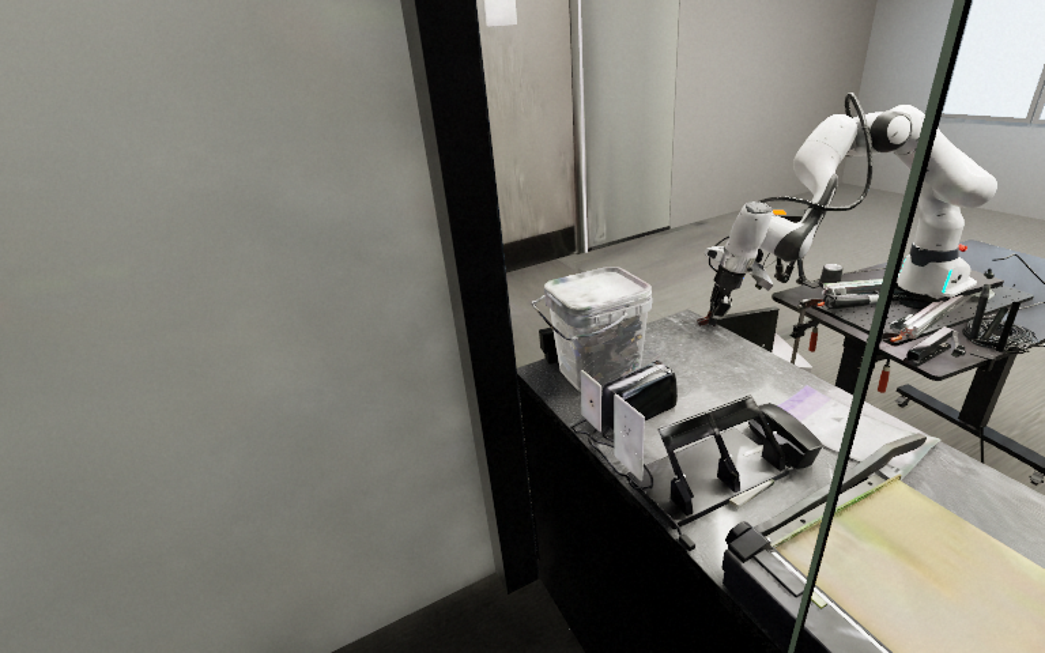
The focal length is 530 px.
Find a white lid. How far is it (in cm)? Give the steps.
Pixel: (598, 298)
Edges: (554, 301), (641, 280)
Span in pixels = √((641 - 554)² + (301 - 280)²) = 89 px
Actual span ≈ 22.7 cm
Depth = focal length × actual span / span in pixels = 530 × 22.7 / 89 = 135.2 cm
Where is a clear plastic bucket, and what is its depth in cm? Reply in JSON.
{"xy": [607, 333], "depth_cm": 125.3}
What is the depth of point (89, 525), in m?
1.20
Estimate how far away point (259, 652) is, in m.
1.55
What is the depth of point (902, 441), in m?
0.98
